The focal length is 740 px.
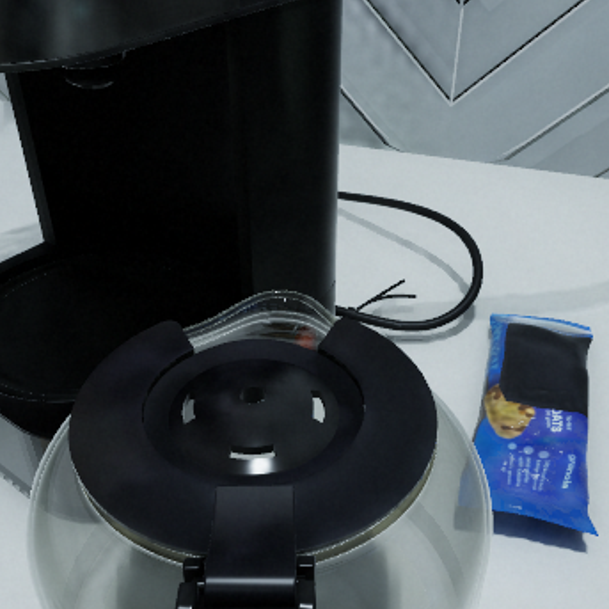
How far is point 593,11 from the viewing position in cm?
48.4

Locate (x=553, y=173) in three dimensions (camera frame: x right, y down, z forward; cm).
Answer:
(17.9, -9.4, 54.5)

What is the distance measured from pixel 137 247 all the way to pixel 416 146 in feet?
0.923

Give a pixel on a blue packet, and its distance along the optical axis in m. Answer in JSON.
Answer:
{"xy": [524, 460], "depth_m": 0.290}

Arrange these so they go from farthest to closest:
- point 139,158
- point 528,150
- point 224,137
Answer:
point 528,150, point 139,158, point 224,137

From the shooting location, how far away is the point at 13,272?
346mm

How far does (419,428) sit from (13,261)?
0.244 m

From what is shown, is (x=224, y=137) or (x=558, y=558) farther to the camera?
(x=224, y=137)

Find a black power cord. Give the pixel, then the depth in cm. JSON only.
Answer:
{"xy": [474, 251], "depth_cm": 38.8}

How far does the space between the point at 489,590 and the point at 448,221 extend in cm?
21.2

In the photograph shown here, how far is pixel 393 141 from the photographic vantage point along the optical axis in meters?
0.576

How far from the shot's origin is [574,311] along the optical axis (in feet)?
1.305

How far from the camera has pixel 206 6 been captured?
0.703 ft

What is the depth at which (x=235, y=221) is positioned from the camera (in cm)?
31.7

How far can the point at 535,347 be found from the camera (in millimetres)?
349

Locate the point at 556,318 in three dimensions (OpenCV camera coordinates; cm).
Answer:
(13.2, 0.8, 39.2)

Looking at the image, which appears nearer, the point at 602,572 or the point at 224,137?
the point at 602,572

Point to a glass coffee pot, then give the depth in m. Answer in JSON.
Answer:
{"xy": [290, 592], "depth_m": 0.138}

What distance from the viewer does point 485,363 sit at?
361mm

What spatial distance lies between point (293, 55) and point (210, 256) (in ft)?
0.382
